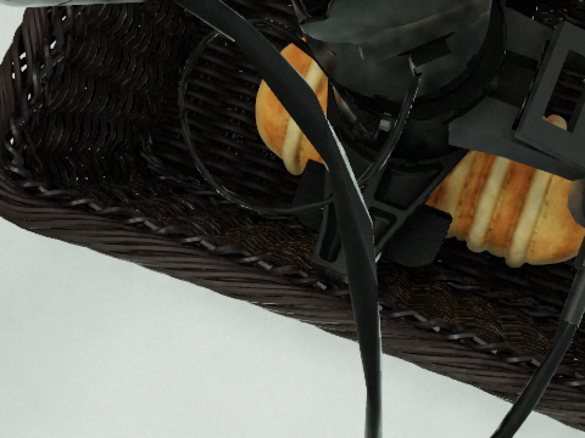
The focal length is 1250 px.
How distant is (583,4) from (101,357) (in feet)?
0.814

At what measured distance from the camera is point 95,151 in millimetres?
506

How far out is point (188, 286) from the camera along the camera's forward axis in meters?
0.535

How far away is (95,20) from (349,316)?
15.4 cm

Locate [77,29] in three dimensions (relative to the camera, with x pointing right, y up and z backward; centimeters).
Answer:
(-7.9, 7.0, -46.5)

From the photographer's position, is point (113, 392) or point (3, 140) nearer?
point (3, 140)

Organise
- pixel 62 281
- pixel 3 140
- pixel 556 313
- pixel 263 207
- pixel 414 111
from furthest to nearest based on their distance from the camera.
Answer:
pixel 62 281, pixel 556 313, pixel 3 140, pixel 414 111, pixel 263 207

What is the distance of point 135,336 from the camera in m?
0.533

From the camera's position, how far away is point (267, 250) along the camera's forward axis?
18.88 inches

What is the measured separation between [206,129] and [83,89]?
70 mm

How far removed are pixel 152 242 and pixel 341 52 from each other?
0.425 ft

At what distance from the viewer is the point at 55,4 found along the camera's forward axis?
0.238 meters

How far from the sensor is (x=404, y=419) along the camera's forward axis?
51.7 cm

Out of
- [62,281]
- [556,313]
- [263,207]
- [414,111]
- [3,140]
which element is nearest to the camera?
[263,207]

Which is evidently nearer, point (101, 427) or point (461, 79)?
point (461, 79)

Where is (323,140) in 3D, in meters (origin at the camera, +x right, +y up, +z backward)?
(0.006, 0.016, -0.248)

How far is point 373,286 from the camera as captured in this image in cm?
26.5

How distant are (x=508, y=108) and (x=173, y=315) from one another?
0.202 m

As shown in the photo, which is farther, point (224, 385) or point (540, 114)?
point (224, 385)

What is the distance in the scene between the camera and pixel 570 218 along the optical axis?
0.483 metres

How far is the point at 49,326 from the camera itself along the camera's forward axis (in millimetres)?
537

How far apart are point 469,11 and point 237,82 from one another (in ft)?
0.787

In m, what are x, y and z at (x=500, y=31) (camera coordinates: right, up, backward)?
(0.065, 0.059, -0.388)
